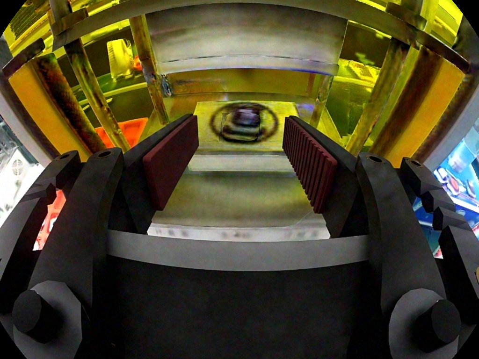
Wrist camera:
I'd like the distance from the camera to the point at column 233, row 231. In centimetres, please. Number only.
21
Left or right: which way must the jaws travel to line up with the point at column 265, row 168?
right
In the wrist camera image, what side-to-side and up-down translation aligns the tool tip with the point at column 232, row 212, in centimetres? Number only. Use signs: + is right and up.
(-1, -11)
In the gripper's own frame, what's the up/down move from the current aim to the point at column 233, row 231, in centimetres? Number only. Positive means up.
-13
The point at column 232, row 212: how far in front of the fingers, along the direction the hand points, in centimetres? Number only.
5
Is moving up or moving down in the wrist cam view what aims the gripper at the point at column 265, row 168?
down
How far ahead, along the approach direction, is the point at column 265, row 168 from the gripper fingers, in centimetres? Number only.
8
